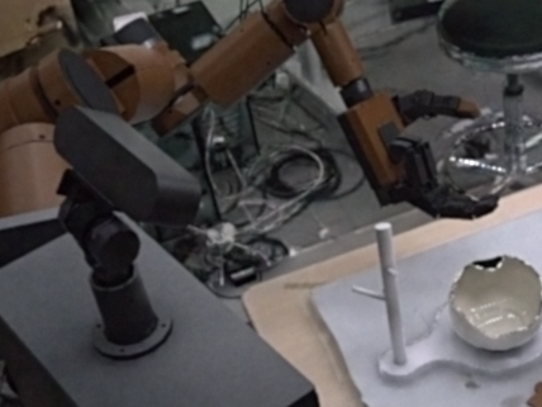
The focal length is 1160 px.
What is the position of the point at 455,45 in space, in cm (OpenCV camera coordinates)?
(39.3, -33.9, 246.1)

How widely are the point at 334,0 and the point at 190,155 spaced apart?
1.196 metres

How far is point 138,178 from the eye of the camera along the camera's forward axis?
894 millimetres

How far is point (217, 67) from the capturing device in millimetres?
1695

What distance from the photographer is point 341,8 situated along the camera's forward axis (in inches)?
66.40

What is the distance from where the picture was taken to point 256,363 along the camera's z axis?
0.977 meters

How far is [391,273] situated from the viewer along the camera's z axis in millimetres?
1429

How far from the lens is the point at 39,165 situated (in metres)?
1.330

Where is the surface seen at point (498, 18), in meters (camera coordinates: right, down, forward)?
(0.488, -0.398, 2.468)

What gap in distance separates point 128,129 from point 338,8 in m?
0.784

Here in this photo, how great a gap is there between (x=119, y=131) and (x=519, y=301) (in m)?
0.834

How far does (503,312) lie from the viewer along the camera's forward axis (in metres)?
1.615

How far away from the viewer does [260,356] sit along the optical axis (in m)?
0.982

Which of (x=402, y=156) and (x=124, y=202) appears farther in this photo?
(x=402, y=156)

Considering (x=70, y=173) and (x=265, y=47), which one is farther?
(x=265, y=47)

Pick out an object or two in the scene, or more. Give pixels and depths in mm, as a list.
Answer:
- white eggshell-shaped bowl (483, 317): 1616 mm
- white stand (436, 351): 1587 mm

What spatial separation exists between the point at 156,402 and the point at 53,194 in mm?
405

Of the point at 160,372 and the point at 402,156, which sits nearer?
the point at 160,372
